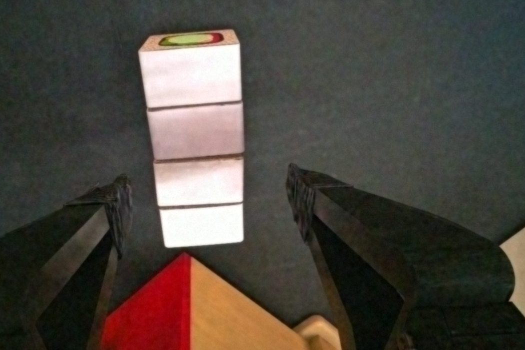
Can you tell how far the white block at pixel (210,55) is from the camera? Use inches. Answer in JSON.
Answer: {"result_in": 5.4}
The white block at pixel (210,55) less wide than 0.59in? Answer in JSON.
Answer: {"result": false}
